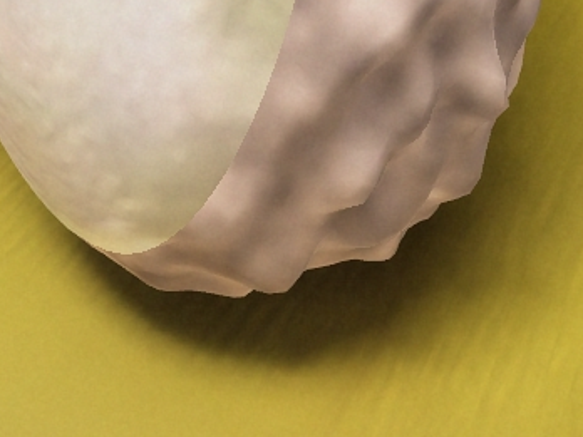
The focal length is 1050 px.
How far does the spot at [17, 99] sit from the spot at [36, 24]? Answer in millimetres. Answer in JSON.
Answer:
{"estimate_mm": 15}
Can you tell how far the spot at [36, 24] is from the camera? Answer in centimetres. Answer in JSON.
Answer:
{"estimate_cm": 14.5}
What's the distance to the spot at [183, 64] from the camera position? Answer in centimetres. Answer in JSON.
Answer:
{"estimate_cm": 13.4}
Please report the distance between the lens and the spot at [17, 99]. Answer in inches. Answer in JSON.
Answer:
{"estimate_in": 6.1}
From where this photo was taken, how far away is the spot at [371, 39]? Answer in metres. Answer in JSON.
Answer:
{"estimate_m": 0.132}
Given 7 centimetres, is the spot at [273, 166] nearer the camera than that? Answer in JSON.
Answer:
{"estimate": false}
